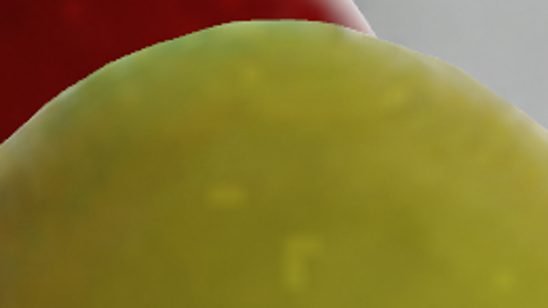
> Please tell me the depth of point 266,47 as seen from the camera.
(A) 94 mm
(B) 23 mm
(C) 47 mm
(A) 94 mm
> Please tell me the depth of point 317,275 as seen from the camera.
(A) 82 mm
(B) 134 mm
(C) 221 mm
(A) 82 mm
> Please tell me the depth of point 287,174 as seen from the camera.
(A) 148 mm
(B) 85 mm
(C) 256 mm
(B) 85 mm
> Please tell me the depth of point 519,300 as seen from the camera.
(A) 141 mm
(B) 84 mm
(B) 84 mm
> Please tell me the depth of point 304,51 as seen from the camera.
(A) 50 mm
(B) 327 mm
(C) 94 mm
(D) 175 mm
(C) 94 mm
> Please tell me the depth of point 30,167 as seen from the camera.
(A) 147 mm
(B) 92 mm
(B) 92 mm
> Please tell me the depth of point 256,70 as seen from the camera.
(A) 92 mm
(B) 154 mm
(A) 92 mm
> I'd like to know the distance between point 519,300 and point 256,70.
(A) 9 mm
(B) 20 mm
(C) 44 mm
(B) 20 mm
